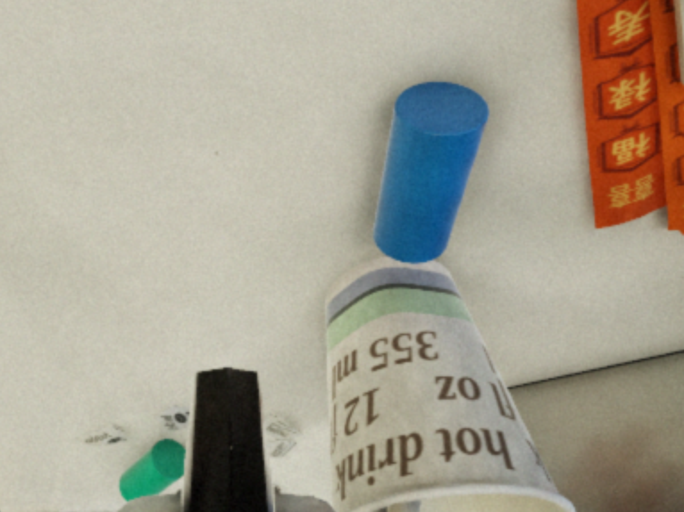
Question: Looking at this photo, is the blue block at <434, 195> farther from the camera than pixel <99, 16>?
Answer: Yes

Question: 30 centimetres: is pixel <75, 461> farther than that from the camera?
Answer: Yes

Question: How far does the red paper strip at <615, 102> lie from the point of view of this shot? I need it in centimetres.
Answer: Roughly 23 centimetres from the viewpoint.

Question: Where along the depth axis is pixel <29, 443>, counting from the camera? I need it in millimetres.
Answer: Looks like 379 millimetres.

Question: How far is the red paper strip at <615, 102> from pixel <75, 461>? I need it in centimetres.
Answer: About 40 centimetres apart.

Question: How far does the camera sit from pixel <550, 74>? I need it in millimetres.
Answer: Roughly 224 millimetres.

